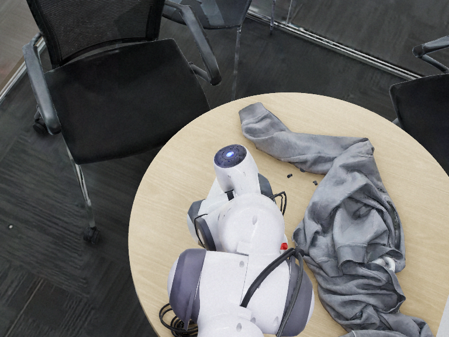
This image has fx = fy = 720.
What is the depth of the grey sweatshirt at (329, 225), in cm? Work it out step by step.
Actual size ≈ 28.9 cm
Opposite edges: (294, 242), (390, 198)
Size in the image = √((390 - 294)² + (242 - 198)²) = 106 px
Distance = focal length · actual size / size in the image = 720 · 28.9 / 106 = 196.3 cm
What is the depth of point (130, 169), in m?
2.82
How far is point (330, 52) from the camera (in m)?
3.19
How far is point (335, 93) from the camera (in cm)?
308.3
